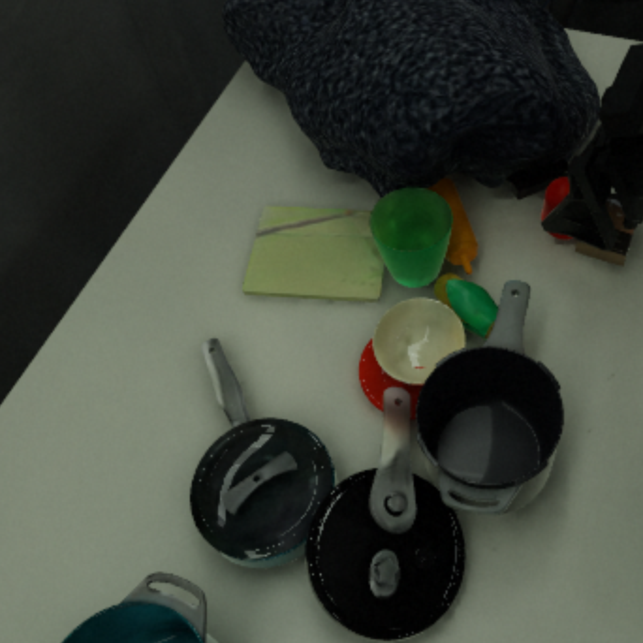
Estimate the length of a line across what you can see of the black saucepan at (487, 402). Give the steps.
True span: about 11.7 cm
Edges: (415, 424), (558, 381)
Span in pixels = sqrt((558 - 415)^2 + (424 - 381)^2) = 149 px
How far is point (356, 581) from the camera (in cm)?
54.2
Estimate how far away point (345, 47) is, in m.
0.742
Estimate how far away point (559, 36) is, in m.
0.903
